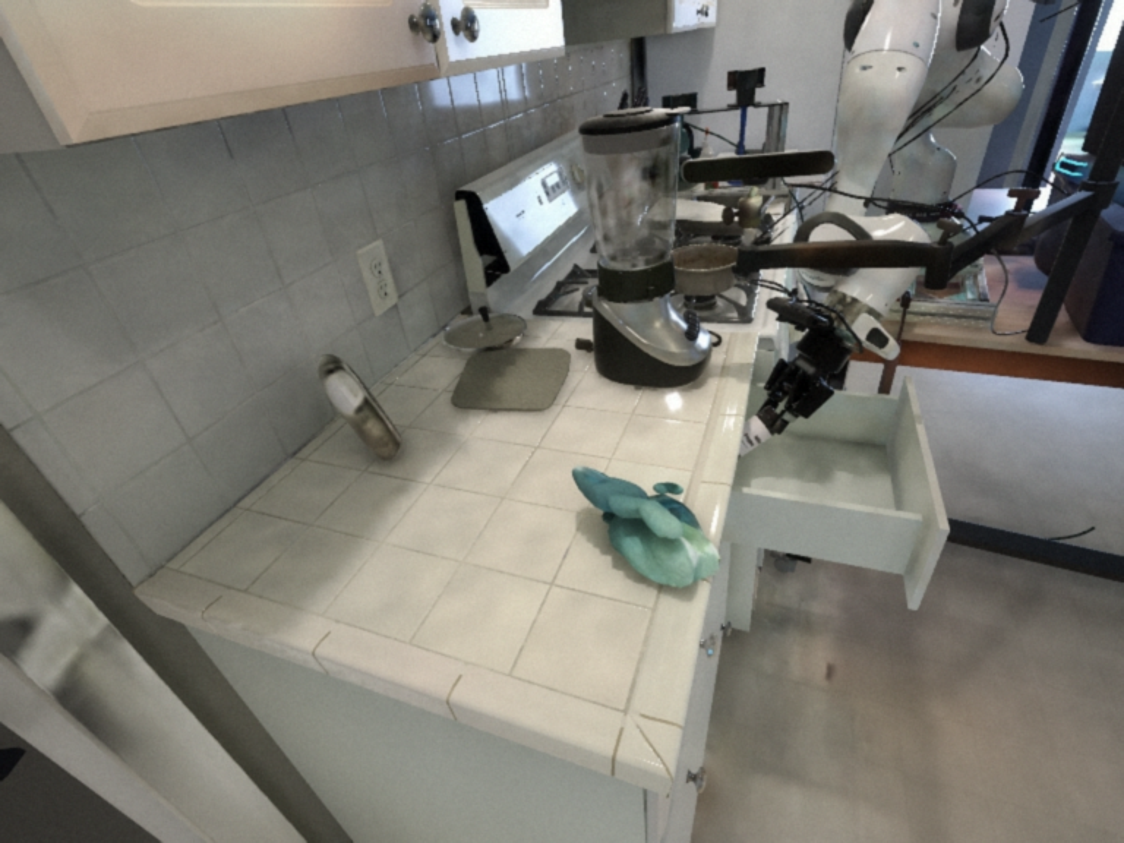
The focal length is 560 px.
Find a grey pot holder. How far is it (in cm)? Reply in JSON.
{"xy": [536, 378], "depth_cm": 94.2}
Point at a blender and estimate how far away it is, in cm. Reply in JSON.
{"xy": [682, 344], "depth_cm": 84.1}
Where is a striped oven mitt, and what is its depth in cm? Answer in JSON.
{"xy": [354, 397], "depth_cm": 73.8}
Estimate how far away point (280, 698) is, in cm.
74.2
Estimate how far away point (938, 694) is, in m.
1.35
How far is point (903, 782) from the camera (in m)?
1.20
